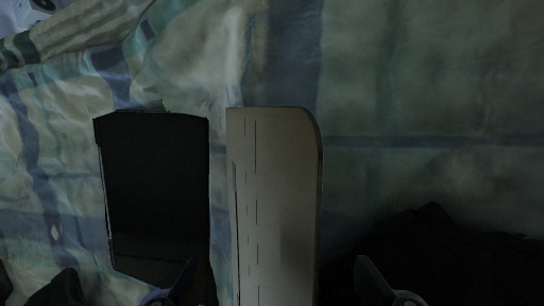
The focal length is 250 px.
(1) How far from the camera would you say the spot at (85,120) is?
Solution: Approx. 40.5cm.
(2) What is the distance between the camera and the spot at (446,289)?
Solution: Approx. 18.3cm.
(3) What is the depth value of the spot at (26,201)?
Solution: Approx. 53.9cm.
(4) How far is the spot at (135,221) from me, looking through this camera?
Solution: Approx. 39.2cm.
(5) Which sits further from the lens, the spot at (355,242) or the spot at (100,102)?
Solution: The spot at (100,102).
